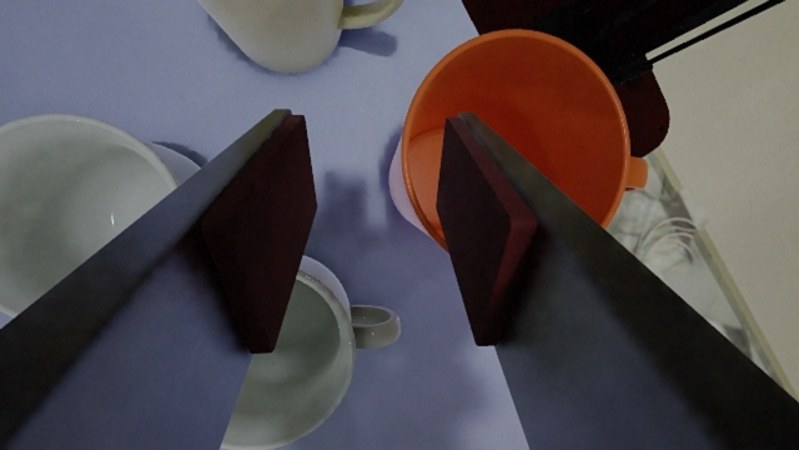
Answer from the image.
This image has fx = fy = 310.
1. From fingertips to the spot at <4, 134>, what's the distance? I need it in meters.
about 0.152 meters
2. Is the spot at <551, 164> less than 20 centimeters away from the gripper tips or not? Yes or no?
yes
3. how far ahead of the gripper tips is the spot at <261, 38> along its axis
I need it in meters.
about 0.105 meters
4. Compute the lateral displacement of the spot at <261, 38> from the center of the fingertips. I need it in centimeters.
left 5.3 centimeters
